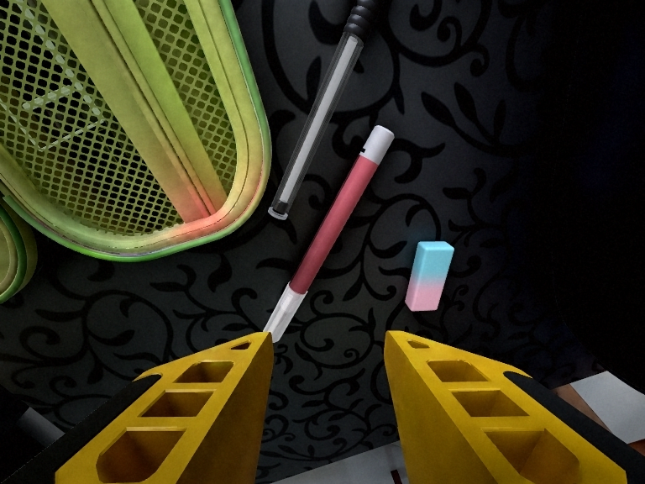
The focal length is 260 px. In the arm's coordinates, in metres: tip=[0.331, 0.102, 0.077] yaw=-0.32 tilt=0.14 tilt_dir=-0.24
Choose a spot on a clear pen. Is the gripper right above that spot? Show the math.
Clear pen: at (285, 192)
Spot straight below the gripper: (310, 260)
Offset right in the picture ~ -0.011 m
Offset up in the picture ~ 0.040 m
Picture right, in the arm's axes = (cos(yaw), sin(yaw)) = (cos(-0.32), sin(-0.32)) = (0.949, -0.315)
Picture up, in the arm's axes = (-sin(yaw), cos(yaw)) = (0.315, 0.949)
Move = offset right * picture right + offset up * picture up = -0.011 * (0.949, -0.315) + 0.040 * (0.315, 0.949) = (0.002, 0.041) m
Target = tip + move = (0.331, 0.102) + (0.002, 0.041) = (0.333, 0.143) m
Distance to move = sqrt(0.002**2 + 0.041**2) = 0.041 m
Lined up (within 0.02 m)? 0.041 >= 0.02, so no
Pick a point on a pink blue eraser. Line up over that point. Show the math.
Pink blue eraser: at (418, 291)
Spot straight below the gripper: (310, 260)
Offset right in the picture ~ 0.069 m
Offset up in the picture ~ -0.028 m
Picture right, in the arm's axes = (cos(yaw), sin(yaw)) = (cos(-0.32), sin(-0.32)) = (0.949, -0.315)
Picture up, in the arm's axes = (-sin(yaw), cos(yaw)) = (0.315, 0.949)
Move = offset right * picture right + offset up * picture up = 0.069 * (0.949, -0.315) + (-0.028) * (0.315, 0.949) = (0.057, -0.048) m
Target = tip + move = (0.331, 0.102) + (0.057, -0.048) = (0.388, 0.054) m
Distance to move = sqrt(0.057**2 + (-0.048)**2) = 0.075 m
Lined up before moving (within 0.02 m)? 0.075 >= 0.02, so no
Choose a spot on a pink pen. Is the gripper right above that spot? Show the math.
Pink pen: at (343, 204)
Spot straight below the gripper: (310, 260)
Offset right in the picture ~ 0.019 m
Offset up in the picture ~ 0.033 m
Picture right, in the arm's axes = (cos(yaw), sin(yaw)) = (cos(-0.32), sin(-0.32)) = (0.949, -0.315)
Picture up, in the arm's axes = (-sin(yaw), cos(yaw)) = (0.315, 0.949)
Move = offset right * picture right + offset up * picture up = 0.019 * (0.949, -0.315) + 0.033 * (0.315, 0.949) = (0.028, 0.025) m
Target = tip + move = (0.331, 0.102) + (0.028, 0.025) = (0.359, 0.127) m
Distance to move = sqrt(0.028**2 + 0.025**2) = 0.038 m
Lined up (within 0.02 m)? 0.038 >= 0.02, so no
